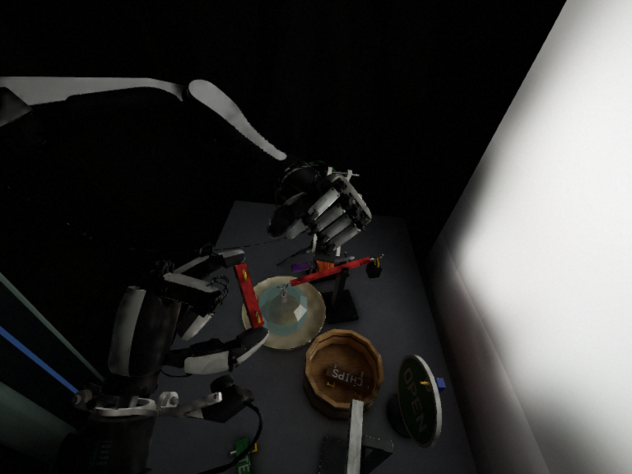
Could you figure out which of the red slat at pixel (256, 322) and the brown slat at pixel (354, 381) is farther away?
The brown slat.
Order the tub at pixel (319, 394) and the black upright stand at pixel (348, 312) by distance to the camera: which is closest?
The tub.
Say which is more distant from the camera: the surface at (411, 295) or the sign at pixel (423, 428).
The surface at (411, 295).
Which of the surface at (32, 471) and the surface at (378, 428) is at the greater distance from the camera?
The surface at (32, 471).
